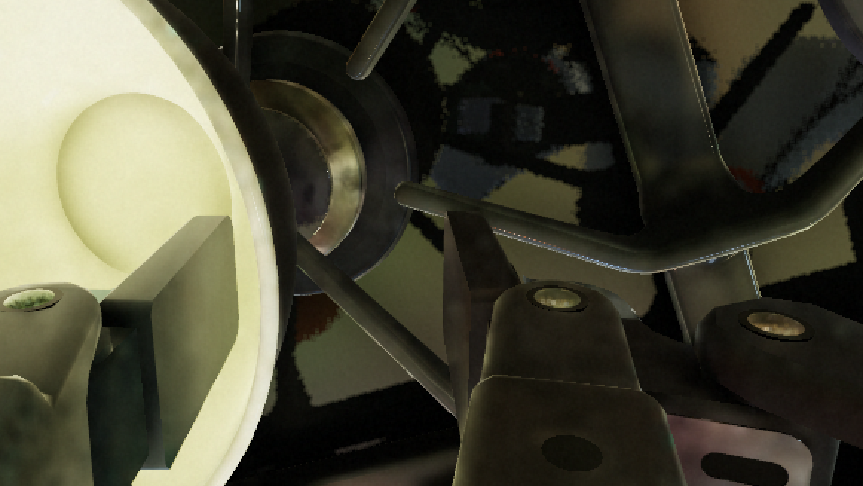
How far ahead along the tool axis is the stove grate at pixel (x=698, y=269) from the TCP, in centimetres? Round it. It's 6 centimetres.
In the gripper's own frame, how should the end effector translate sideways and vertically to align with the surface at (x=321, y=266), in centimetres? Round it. The sideways and vertical offset from the gripper's axis to the surface at (x=321, y=266) is 1 centimetre to the left and 2 centimetres down.
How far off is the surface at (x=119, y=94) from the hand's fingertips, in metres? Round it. About 0.08 metres.
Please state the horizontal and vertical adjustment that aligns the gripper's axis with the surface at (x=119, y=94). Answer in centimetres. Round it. It's 6 centimetres to the left and 2 centimetres up.
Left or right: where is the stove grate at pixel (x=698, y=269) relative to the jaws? Should be right.
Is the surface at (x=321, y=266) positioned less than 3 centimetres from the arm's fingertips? No.
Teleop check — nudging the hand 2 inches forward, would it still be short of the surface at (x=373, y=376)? Yes.
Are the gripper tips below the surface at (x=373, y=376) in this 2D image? No.
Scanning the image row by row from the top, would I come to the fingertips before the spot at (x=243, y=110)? No.
